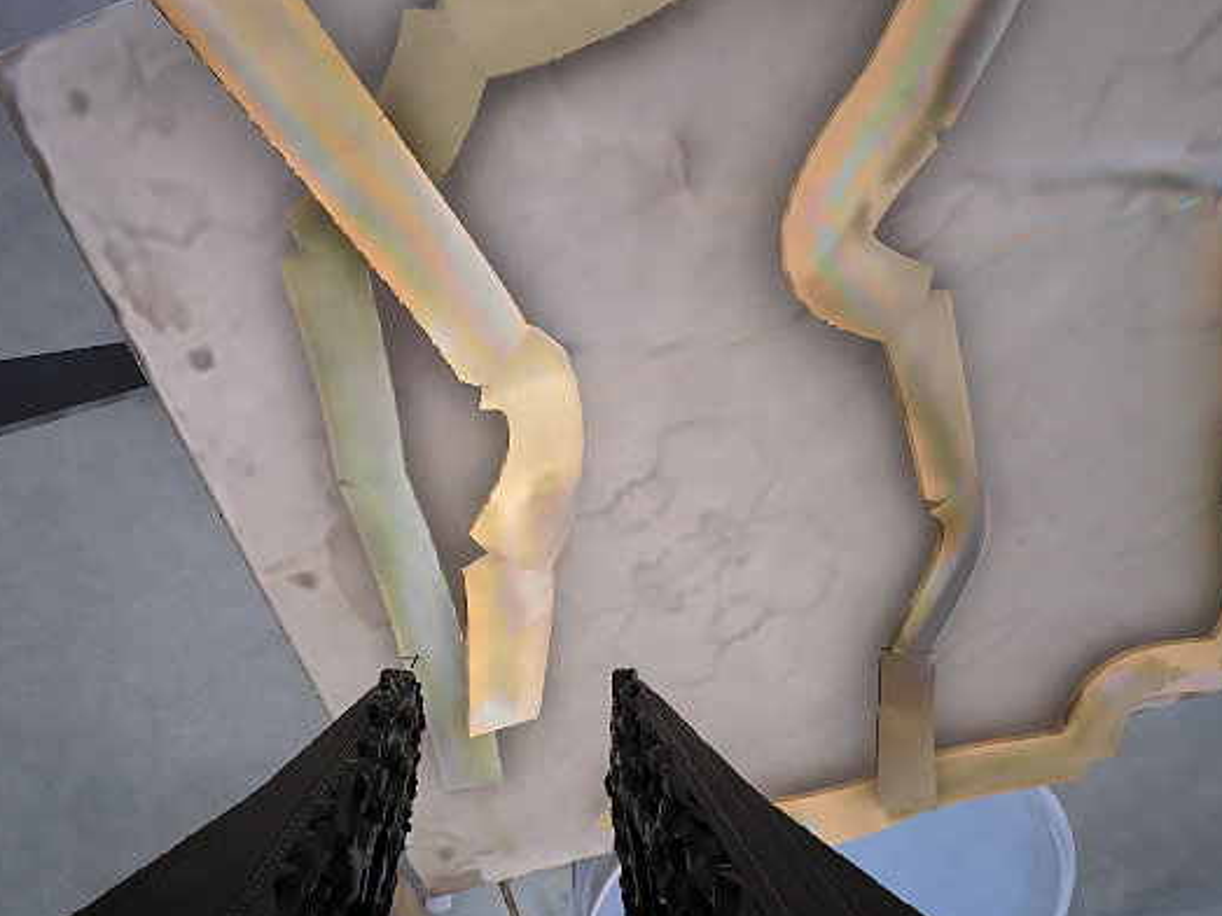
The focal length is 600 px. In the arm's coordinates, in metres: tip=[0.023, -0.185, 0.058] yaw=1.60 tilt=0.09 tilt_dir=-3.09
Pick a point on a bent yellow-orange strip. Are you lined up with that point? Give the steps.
Bent yellow-orange strip: pixel (356, 136)
Spot straight below the gripper: (519, 538)
Offset right in the picture ≈ -0.033 m
Offset up in the picture ≈ 0.087 m
Picture right, in the arm's axes = (cos(yaw), sin(yaw)) = (cos(1.60), sin(1.60)) = (-0.029, 1.000)
Picture up, in the arm's axes = (-sin(yaw), cos(yaw)) = (-1.000, -0.029)
Move = offset right · picture right + offset up · picture up = -0.033 · (-0.029, 1.000) + 0.087 · (-1.000, -0.029) = (-0.086, -0.036) m
Goal = tip + move = (0.023, -0.185) + (-0.086, -0.036) = (-0.063, -0.221) m
Length of the move = √((-0.086)² + (-0.036)²) = 0.093 m
Lined up (within 0.02 m)? 0.093 ≥ 0.02, so no
